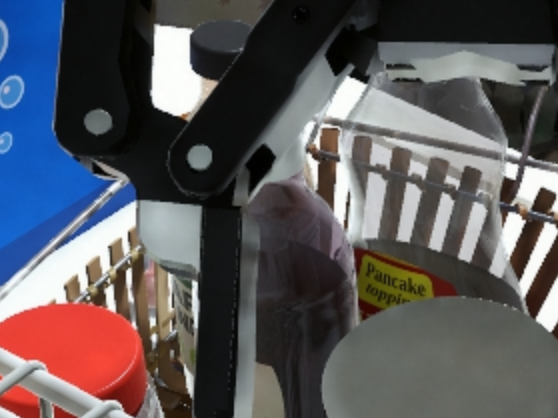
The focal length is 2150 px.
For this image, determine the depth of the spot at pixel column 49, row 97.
About 104.3 cm.
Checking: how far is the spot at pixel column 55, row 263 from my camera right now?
About 108.1 cm.
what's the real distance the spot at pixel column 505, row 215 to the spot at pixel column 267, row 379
About 17.3 cm.
